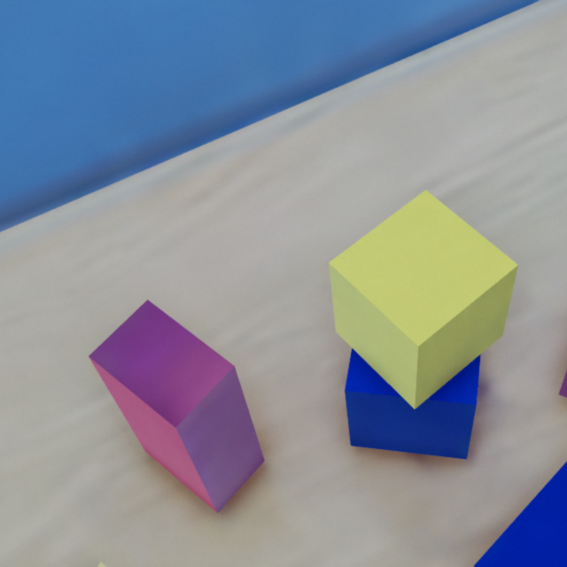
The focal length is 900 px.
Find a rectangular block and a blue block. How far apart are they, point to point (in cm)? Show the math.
Rectangular block: pixel (201, 432), depth ≈ 19.4 cm
Blue block: pixel (455, 412), depth ≈ 20.8 cm
Difference across the image ≈ 5.8 cm
Depth difference = 20.8 − 19.4 = 1.4 cm
Total distance = √(difference across the image² + depth difference²) = √(5.8² + 1.4²) = 6.0 cm
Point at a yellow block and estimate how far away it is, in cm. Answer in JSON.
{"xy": [422, 305], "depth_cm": 18.3}
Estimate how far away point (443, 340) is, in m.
0.186
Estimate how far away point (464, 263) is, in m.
0.187
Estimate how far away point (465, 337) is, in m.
0.194
